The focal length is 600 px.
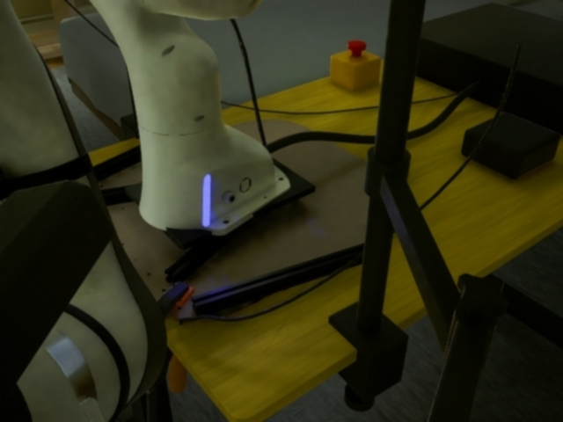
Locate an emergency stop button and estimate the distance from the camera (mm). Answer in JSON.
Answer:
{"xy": [349, 69], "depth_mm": 1262}

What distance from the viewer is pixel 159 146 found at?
0.760m

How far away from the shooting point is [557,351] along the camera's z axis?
5.650ft

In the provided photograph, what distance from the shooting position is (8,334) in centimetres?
19.1

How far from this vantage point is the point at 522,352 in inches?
67.68

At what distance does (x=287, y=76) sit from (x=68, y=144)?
1664mm

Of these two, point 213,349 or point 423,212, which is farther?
point 423,212

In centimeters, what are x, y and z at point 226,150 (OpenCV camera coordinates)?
(-7.3, -8.0, 80.0)

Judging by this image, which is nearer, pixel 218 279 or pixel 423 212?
pixel 218 279

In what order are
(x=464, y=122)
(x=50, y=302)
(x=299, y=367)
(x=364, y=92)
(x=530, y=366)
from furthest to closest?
(x=530, y=366) → (x=364, y=92) → (x=464, y=122) → (x=299, y=367) → (x=50, y=302)

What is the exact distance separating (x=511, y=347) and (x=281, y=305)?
1266mm

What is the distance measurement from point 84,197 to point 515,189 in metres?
0.858

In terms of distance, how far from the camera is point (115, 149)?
42.42 inches

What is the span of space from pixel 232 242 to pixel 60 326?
0.509m

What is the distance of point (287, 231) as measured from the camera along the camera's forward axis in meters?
0.863

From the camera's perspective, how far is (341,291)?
76.9cm

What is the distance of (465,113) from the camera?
119.3 cm

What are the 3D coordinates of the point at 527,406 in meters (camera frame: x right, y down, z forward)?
(0.643, 0.512, 1.568)
